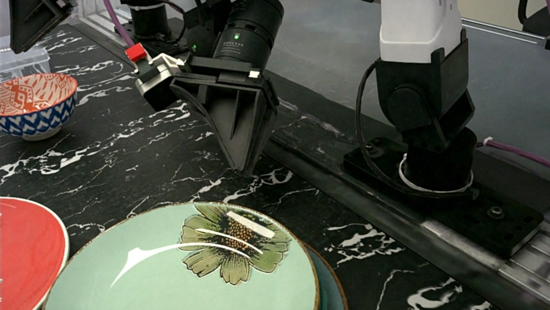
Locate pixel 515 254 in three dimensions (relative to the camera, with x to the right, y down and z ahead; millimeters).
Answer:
(215, 88, 446)

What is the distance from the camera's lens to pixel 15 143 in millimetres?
644

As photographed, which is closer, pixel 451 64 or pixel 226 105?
pixel 451 64

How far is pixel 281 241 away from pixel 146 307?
11.7 cm

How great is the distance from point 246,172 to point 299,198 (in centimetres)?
7.3

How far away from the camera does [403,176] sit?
50.0 centimetres

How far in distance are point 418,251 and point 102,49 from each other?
69.4cm

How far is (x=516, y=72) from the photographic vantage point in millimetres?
751

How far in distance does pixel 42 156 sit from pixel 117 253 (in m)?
0.265

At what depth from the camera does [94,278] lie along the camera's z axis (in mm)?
395

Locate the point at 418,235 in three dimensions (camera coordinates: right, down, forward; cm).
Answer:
(13.7, 7.7, 47.7)

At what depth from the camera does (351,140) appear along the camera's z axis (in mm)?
617

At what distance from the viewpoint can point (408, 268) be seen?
17.10 inches

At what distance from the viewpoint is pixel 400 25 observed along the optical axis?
1.388 ft

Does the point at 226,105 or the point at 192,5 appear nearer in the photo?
the point at 226,105

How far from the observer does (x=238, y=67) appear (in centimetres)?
49.1

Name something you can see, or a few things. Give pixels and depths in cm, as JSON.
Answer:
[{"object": "patterned bowl", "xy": [40, 109], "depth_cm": 59.4}]

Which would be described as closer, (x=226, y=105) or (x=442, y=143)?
(x=442, y=143)
